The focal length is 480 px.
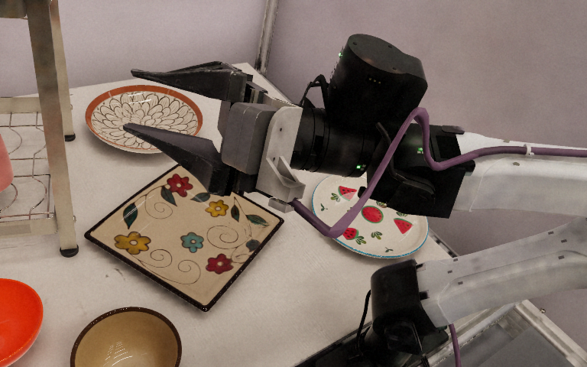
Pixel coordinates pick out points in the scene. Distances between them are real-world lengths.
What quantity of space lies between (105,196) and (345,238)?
392 millimetres

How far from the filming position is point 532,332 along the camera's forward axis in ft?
2.41

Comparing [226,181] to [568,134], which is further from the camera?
[568,134]

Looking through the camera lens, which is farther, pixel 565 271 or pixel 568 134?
pixel 568 134

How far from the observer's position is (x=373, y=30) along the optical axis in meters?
0.93

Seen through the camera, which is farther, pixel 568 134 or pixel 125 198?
pixel 125 198

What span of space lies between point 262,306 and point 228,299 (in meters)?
0.05

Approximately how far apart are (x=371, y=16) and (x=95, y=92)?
567 millimetres

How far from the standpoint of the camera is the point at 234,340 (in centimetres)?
62.5

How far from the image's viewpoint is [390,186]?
0.41 m

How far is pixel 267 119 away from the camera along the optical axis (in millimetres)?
307

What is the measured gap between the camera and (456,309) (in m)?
0.53

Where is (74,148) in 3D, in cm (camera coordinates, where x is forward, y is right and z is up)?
(83.9, -38.0, 6.0)

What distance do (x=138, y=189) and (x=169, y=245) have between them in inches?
5.53

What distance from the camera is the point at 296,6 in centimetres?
109.7

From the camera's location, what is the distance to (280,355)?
0.62m

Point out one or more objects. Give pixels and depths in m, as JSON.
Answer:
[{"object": "square beige plate", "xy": [160, 214], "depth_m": 0.750}, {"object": "silver dish rack", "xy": [53, 93], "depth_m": 0.518}]

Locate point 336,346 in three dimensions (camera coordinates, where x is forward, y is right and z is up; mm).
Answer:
(653, 58, -220)
